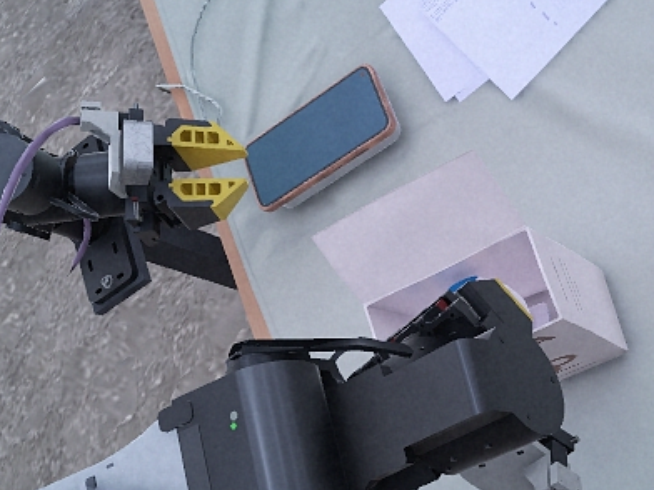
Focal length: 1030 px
Find the real distance, not the image one, between point 174,145 and point 192,147.
0.6 in.

Using depth, how far is the phone at pixel 349,122 from point 204,312?
(a) 36.9 in (b) 14.2 in (c) 22.9 in
a

Give an estimate of the distance between point 329,480 and point 114,204.
(a) 9.6 in (b) 18.7 in
b

Figure out whether the phone at pixel 349,122 or point 329,480 is nearer the camera.
(a) point 329,480 (b) the phone at pixel 349,122
a

